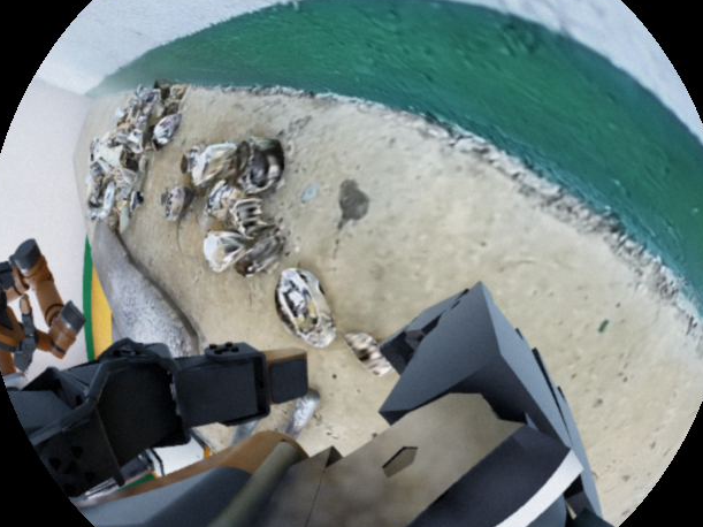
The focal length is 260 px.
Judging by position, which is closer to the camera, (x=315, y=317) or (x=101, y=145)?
(x=315, y=317)

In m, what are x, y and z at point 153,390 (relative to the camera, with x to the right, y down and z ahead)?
(-0.078, 0.050, 0.071)

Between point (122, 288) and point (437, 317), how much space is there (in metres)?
0.528

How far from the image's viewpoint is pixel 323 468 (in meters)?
0.025

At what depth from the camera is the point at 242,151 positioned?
210 mm

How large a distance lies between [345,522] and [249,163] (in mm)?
249

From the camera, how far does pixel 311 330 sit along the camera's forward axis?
205 millimetres

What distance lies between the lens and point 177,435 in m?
0.076

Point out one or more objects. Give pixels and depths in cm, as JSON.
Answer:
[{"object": "oyster shell", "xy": [256, 258], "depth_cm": 22.1}, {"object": "striped shell", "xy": [373, 354], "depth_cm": 17.7}]

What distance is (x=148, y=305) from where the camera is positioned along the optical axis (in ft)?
0.982

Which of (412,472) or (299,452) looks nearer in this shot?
(412,472)

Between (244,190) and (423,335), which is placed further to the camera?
(244,190)

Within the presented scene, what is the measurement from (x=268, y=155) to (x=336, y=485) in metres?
0.237

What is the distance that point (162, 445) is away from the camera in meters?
0.067

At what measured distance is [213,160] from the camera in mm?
227

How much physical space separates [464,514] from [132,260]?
528 mm

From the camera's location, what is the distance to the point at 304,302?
0.207 metres

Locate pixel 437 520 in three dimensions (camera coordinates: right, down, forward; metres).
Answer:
(0.007, 0.020, 0.012)
